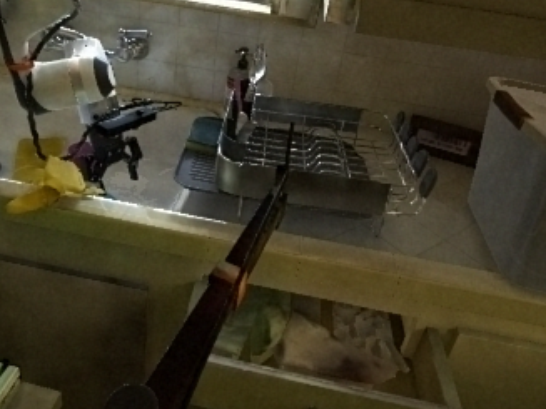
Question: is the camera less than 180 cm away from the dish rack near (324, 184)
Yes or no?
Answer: Yes.

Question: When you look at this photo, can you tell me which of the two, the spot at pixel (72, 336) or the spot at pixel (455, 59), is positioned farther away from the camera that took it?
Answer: The spot at pixel (455, 59).

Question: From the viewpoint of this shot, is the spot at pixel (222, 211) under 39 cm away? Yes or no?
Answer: No.

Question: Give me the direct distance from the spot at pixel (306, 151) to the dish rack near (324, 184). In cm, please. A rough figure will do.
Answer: 21 cm.

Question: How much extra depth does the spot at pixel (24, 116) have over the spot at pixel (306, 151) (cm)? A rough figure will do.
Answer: 27 cm.

